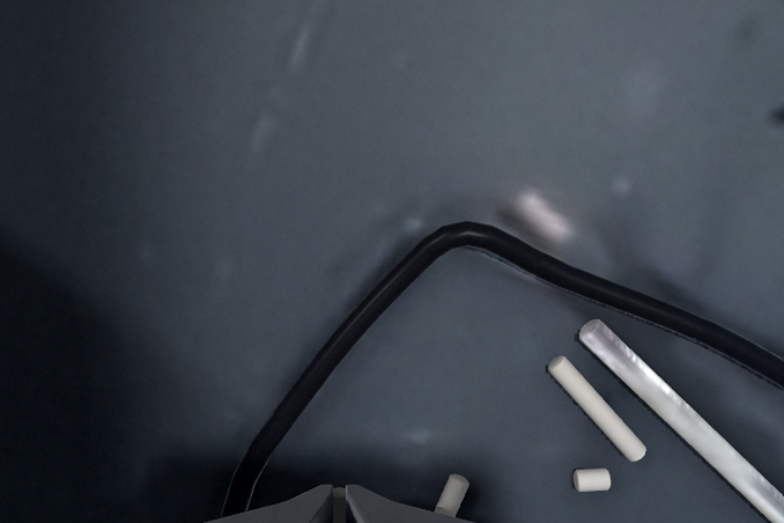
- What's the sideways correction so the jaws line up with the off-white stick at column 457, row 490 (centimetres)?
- right by 2.5 cm
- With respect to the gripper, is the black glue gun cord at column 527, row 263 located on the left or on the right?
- right
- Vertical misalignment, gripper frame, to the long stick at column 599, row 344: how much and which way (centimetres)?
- up by 3.5 cm
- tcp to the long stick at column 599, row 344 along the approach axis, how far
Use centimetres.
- approximately 0.6 cm
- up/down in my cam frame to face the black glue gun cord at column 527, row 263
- up
